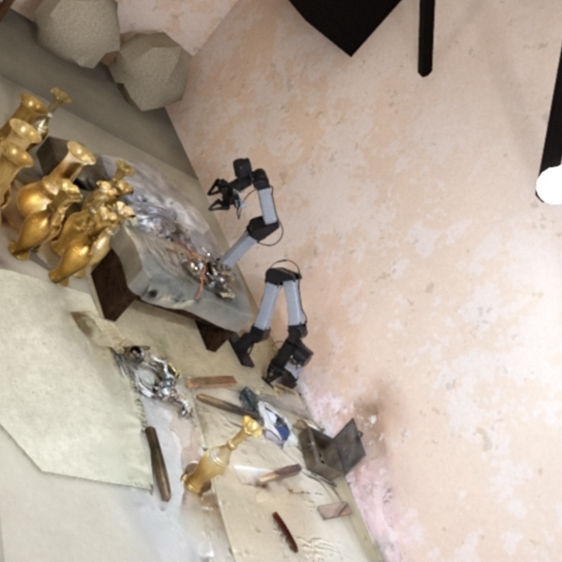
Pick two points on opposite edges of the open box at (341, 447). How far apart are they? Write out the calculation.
Real size: about 23.5 cm
Opposite edges: (303, 457), (362, 443)
Size in pixels = sqrt((362 - 303)^2 + (457 - 443)^2) = 61 px
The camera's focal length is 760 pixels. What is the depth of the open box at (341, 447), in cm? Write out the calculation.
Distance = focal length * real size / size in pixels = 760 * 23.5 / 61 = 292.8 cm
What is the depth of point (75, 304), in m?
2.647
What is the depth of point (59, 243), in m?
2.811
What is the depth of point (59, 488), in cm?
200.5
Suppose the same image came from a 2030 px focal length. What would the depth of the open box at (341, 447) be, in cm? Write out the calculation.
Distance = focal length * real size / size in pixels = 2030 * 23.5 / 61 = 782.0 cm
